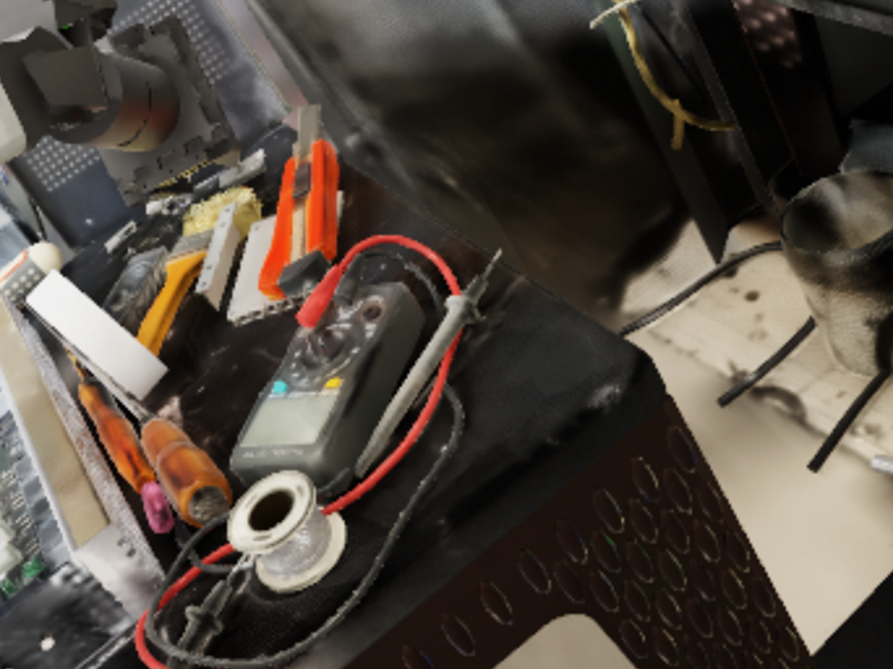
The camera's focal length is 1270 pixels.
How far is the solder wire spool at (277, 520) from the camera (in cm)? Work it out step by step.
Physical size ≈ 5.4 cm
Edges: (250, 486), (323, 577)
Size in pixels = sqrt((323 - 250)^2 + (577 - 486)^2) = 117 px
Depth = focal length * physical size / size in pixels = 1270 * 5.4 / 117 = 58.6 cm
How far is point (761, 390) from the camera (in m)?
1.012
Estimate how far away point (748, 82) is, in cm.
109.2
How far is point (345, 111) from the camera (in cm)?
100.8
